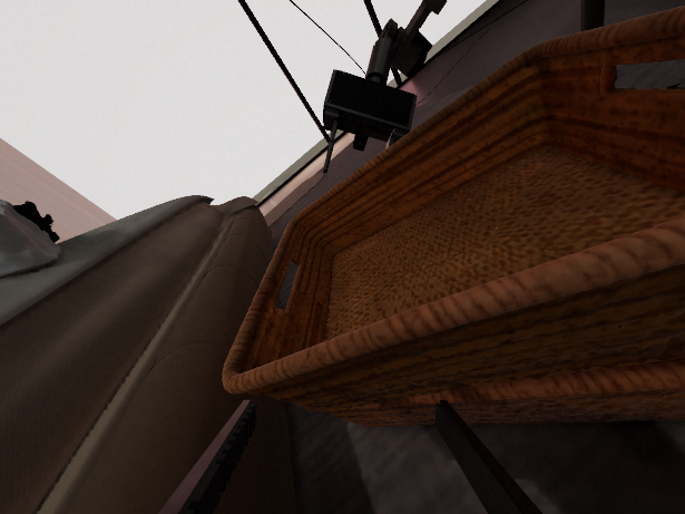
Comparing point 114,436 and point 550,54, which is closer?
point 114,436

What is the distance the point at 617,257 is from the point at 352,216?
0.325 meters

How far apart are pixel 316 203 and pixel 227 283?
0.223m

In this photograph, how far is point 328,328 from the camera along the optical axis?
0.982 feet

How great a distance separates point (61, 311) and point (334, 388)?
0.357 meters

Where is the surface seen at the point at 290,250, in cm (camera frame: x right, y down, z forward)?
(-8.6, -1.0, 34.0)

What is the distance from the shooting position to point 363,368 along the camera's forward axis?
0.470ft

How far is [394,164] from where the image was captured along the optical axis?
1.059 ft

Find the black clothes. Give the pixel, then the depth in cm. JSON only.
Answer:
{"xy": [45, 223], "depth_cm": 32.8}

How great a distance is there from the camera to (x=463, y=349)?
12.6cm

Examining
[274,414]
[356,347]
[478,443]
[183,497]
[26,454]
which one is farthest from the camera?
[274,414]

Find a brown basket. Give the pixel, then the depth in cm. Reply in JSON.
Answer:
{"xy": [468, 229], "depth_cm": 28.0}

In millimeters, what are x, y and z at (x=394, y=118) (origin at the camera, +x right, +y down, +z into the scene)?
(92, -246, 382)

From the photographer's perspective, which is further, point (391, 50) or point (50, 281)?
point (391, 50)

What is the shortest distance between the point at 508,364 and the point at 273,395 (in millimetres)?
175

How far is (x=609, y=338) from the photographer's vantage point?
112 mm

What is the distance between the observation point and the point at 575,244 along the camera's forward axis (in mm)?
195

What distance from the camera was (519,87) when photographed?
0.264m

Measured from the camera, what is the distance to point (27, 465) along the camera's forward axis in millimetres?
161
